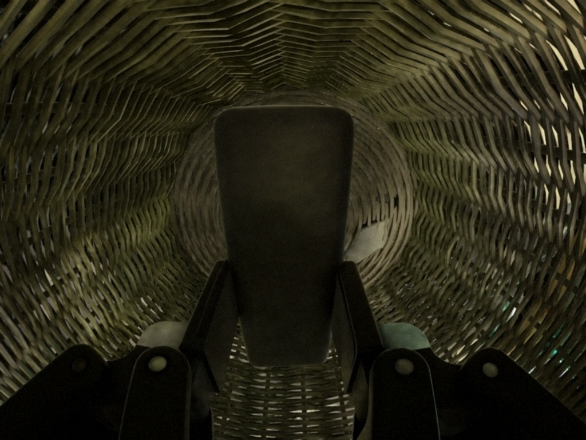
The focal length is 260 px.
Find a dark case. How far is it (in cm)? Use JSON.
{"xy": [289, 158], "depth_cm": 6.1}
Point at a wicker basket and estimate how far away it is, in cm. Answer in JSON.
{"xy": [371, 63], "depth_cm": 8.8}
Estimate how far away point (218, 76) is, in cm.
10.2
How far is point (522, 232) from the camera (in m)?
0.088
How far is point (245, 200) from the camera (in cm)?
6.6
